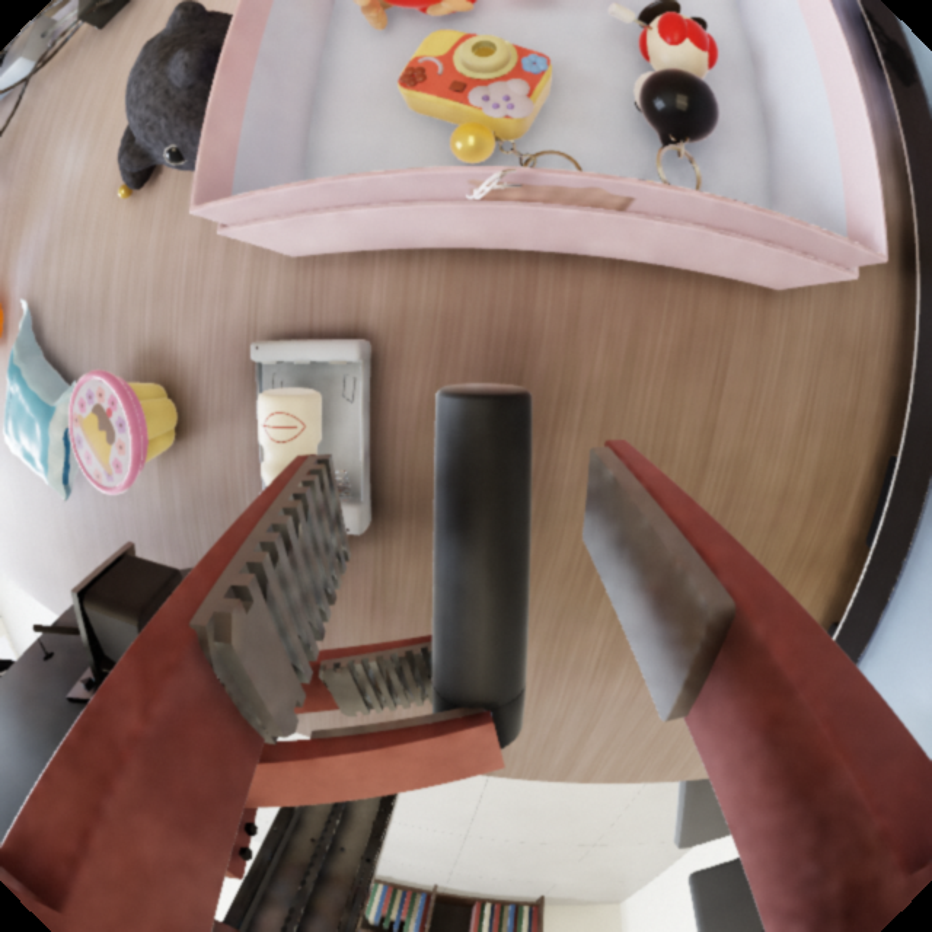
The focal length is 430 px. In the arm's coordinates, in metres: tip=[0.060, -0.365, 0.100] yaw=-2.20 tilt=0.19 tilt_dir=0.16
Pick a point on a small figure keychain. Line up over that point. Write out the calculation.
Small figure keychain: pixel (693, 104)
Spot straight below the gripper: (473, 473)
Offset right in the picture ≈ 0.073 m
Offset up in the picture ≈ 0.110 m
Picture right, in the arm's axes = (cos(yaw), sin(yaw)) = (cos(-2.20), sin(-2.20)) = (-0.589, -0.808)
Picture up, in the arm's axes = (-sin(yaw), cos(yaw)) = (0.808, -0.589)
Move = offset right × picture right + offset up × picture up = 0.073 × (-0.589, -0.808) + 0.110 × (0.808, -0.589) = (0.046, -0.124) m
Goal = tip + move = (0.060, -0.365) + (0.046, -0.124) = (0.106, -0.489) m
Length of the move = √(0.046² + (-0.124)²) = 0.132 m
Already lined up (within 0.02 m)? 0.132 ≥ 0.02, so no
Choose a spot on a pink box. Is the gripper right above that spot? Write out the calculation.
Pink box: pixel (482, 217)
Spot straight below the gripper: (473, 473)
Offset right in the picture ≈ 0.002 m
Offset up in the picture ≈ 0.062 m
Picture right, in the arm's axes = (cos(yaw), sin(yaw)) = (cos(-2.20), sin(-2.20)) = (-0.589, -0.808)
Picture up, in the arm's axes = (-sin(yaw), cos(yaw)) = (0.808, -0.589)
Move = offset right × picture right + offset up × picture up = 0.002 × (-0.589, -0.808) + 0.062 × (0.808, -0.589) = (0.049, -0.038) m
Goal = tip + move = (0.060, -0.365) + (0.049, -0.038) = (0.109, -0.403) m
Length of the move = √(0.049² + (-0.038)²) = 0.062 m
Lined up (within 0.02 m)? 0.062 ≥ 0.02, so no
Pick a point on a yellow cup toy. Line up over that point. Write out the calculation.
Yellow cup toy: pixel (98, 402)
Spot straight below the gripper: (473, 473)
Offset right in the picture ≈ -0.166 m
Offset up in the picture ≈ 0.022 m
Picture right, in the arm's axes = (cos(yaw), sin(yaw)) = (cos(-2.20), sin(-2.20)) = (-0.589, -0.808)
Picture up, in the arm's axes = (-sin(yaw), cos(yaw)) = (0.808, -0.589)
Move = offset right × picture right + offset up × picture up = -0.166 × (-0.589, -0.808) + 0.022 × (0.808, -0.589) = (0.116, 0.121) m
Goal = tip + move = (0.060, -0.365) + (0.116, 0.121) = (0.176, -0.244) m
Length of the move = √(0.116² + 0.121²) = 0.168 m
Already lined up (within 0.02 m)? 0.168 ≥ 0.02, so no
